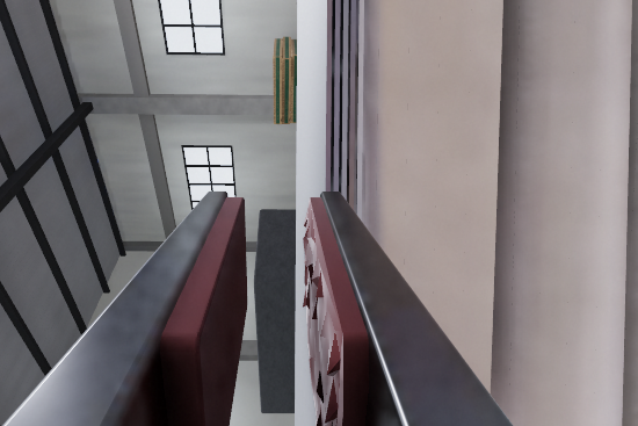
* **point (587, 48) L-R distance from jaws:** Right 8 centimeters
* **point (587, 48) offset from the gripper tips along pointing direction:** 5 centimeters
